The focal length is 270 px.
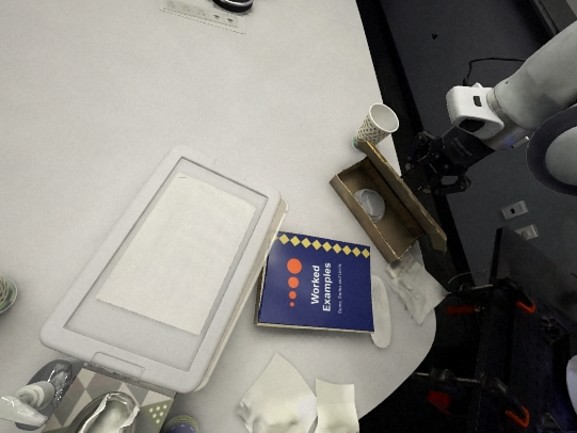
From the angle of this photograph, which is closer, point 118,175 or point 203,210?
point 203,210

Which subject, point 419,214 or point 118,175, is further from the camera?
point 419,214

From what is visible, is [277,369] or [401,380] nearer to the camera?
[277,369]

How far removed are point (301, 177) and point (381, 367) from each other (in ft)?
1.51

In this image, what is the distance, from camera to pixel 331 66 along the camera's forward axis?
0.89 meters

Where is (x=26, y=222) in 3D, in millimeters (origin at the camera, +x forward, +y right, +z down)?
(471, -435, 11)

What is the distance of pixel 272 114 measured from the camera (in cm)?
73.6

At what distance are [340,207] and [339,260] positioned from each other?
163 millimetres

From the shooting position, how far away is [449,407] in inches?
22.35

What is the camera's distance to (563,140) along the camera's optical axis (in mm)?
282

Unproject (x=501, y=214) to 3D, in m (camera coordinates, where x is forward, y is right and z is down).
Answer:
(1.439, 1.146, -0.005)

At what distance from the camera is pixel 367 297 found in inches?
22.14

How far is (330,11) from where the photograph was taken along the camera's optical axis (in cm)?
101.6

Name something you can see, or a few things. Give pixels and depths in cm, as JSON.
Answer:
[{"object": "brown cardboard box", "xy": [399, 218], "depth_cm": 72.7}, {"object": "used tissue", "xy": [292, 403], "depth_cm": 47.5}, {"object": "book", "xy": [290, 279], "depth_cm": 52.5}, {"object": "paper cup", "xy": [370, 131], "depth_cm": 70.5}, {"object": "white paper", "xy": [182, 231], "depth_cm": 41.9}, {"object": "white container lid", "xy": [182, 352], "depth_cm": 35.9}]

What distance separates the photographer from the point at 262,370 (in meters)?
0.49

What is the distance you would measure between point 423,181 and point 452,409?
161.0 cm

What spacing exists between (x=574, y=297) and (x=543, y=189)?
0.88m

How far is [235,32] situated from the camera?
2.668 feet
